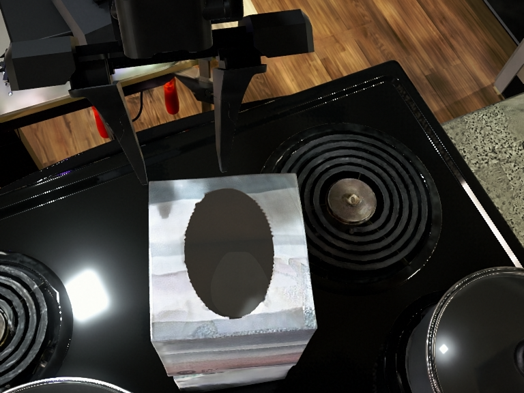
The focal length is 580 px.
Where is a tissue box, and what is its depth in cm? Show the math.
Position in the image: (256, 230)
Edge pixels: (149, 279), (309, 268)
Size in pixels = sqrt((309 - 149)**2 + (279 - 268)**2) = 160 px
Actual size ~ 11.1 cm
Distance = focal length * actual size / size in pixels = 580 * 11.1 / 160 = 40.2 cm
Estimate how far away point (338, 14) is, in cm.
203.8
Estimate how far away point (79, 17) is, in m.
0.817
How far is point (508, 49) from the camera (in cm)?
203.0
